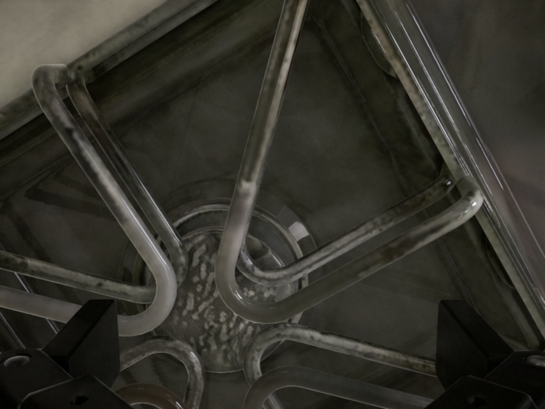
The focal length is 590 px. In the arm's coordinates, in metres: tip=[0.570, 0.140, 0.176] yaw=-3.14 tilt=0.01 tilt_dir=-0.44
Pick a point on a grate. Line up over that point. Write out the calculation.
Grate: at (449, 216)
Going straight down, the gripper lands at: (276, 234)
Offset right in the image ≈ 0.055 m
Offset up in the image ≈ 0.026 m
Image right, in the arm's axes = (cos(yaw), sin(yaw)) = (cos(-3.14), sin(-3.14)) = (-1.000, -0.002)
Image up, in the arm's axes = (-sin(yaw), cos(yaw)) = (0.002, -1.000)
Move = offset right * image right + offset up * image up = 0.055 * (-1.000, -0.002) + 0.026 * (0.002, -1.000) = (-0.055, -0.026) m
New position = tip + move = (0.570, 0.140) + (-0.055, -0.026) = (0.515, 0.114) m
Length of the move = sqrt((-0.055)^2 + (-0.026)^2) = 0.061 m
Lined up to begin with (within 0.02 m)? 0.061 >= 0.02, so no
